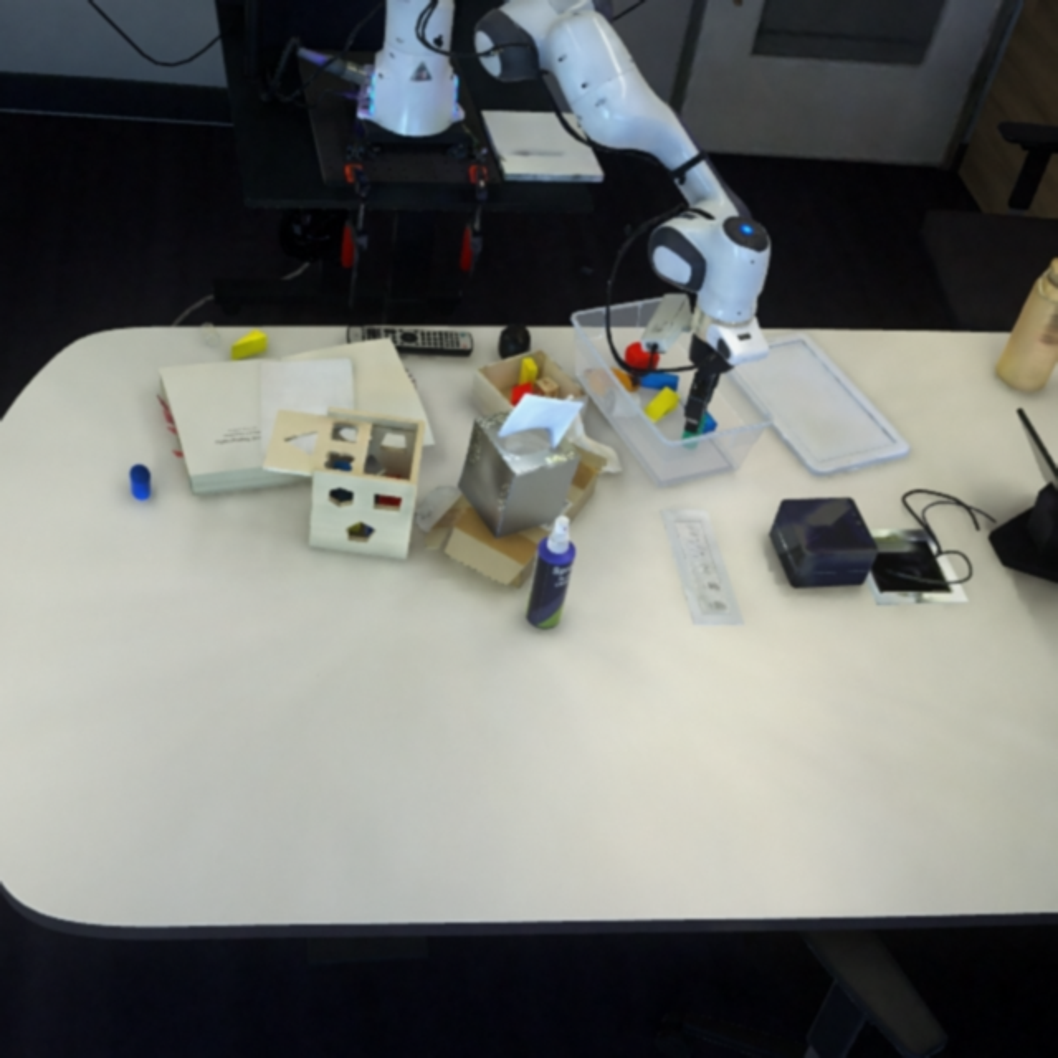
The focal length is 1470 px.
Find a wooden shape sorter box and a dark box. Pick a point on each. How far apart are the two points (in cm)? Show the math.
Wooden shape sorter box: at (338, 448), depth ~ 202.2 cm
Dark box: at (830, 531), depth ~ 213.8 cm
Difference in the image plane ~ 71.2 cm
Depth difference = 213.8 - 202.2 = 11.6 cm
Straight-line distance = sqrt(difference in the image plane**2 + depth difference**2) = sqrt(71.2**2 + 11.6**2) = 72.1 cm
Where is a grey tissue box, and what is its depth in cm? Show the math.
Position in the image: (534, 490)
Opposite edges: (464, 460), (566, 496)
Apparent size = sqrt((566 - 464)**2 + (496 - 460)**2) = 108 px
True size ~ 15.3 cm
Distance from the camera = focal length * true size / apparent size = 1470 * 15.3 / 108 = 208.2 cm
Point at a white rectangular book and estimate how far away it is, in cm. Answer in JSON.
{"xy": [219, 420], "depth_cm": 215.7}
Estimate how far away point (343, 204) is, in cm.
244.1
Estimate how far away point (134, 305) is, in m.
3.610
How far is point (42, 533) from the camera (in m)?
2.006
